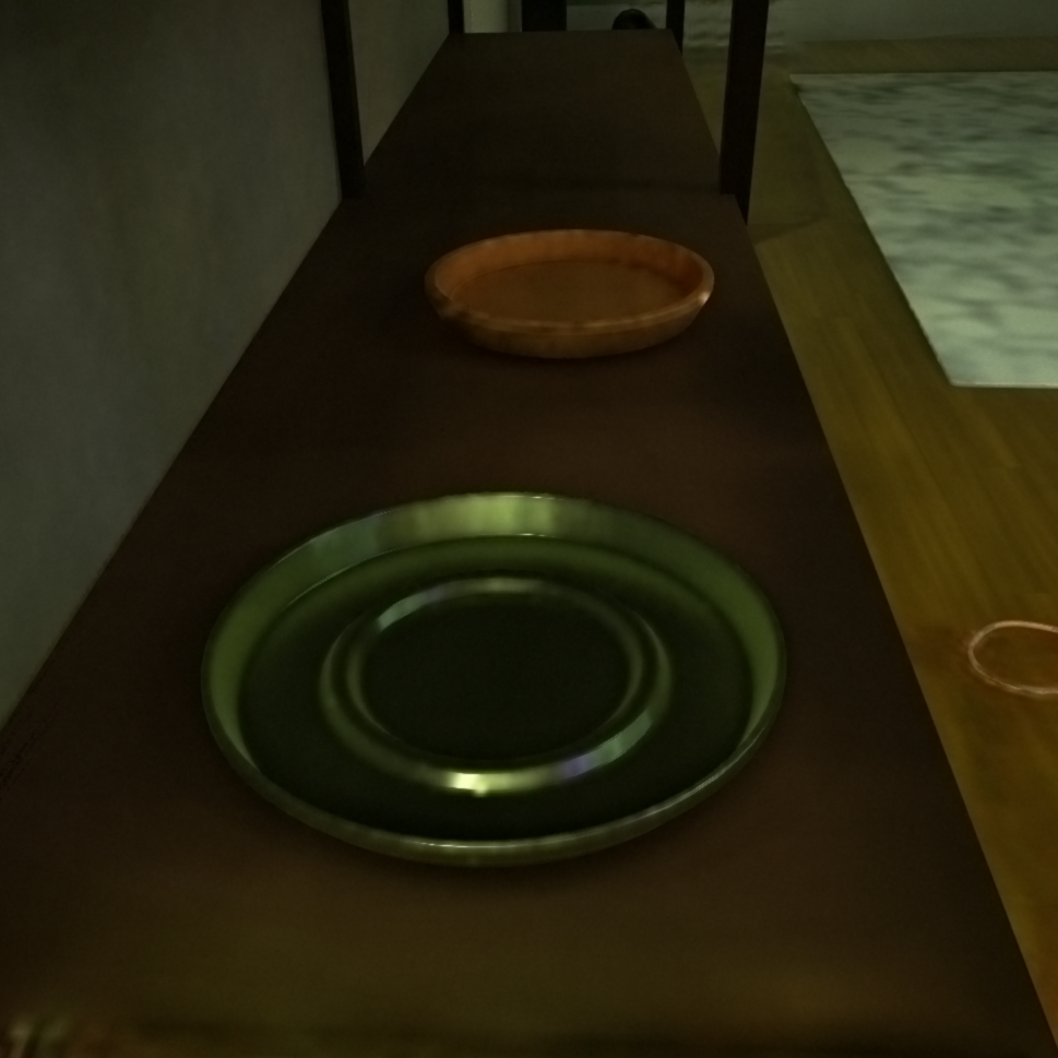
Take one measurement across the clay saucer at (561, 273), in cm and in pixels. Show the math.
True size ≈ 17.0 cm
Opposite edges: (426, 293), (710, 293)
Apparent size = 710 − 426 = 284 px
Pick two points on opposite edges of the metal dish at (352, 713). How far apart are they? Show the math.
True size ≈ 20.2 cm
Opposite edges: (201, 679), (784, 679)
Apparent size = 784 − 201 = 583 px
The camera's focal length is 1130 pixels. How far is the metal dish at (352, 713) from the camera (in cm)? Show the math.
Depth = focal length × true size ÷ apparent size = 1130 × 20.2 ÷ 583 = 39.2 cm
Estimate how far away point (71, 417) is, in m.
0.457
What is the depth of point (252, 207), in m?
0.703
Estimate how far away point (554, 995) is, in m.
0.301
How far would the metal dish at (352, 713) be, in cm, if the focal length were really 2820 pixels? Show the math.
Depth = focal length × true size ÷ apparent size = 2820 × 20.2 ÷ 583 = 97.7 cm
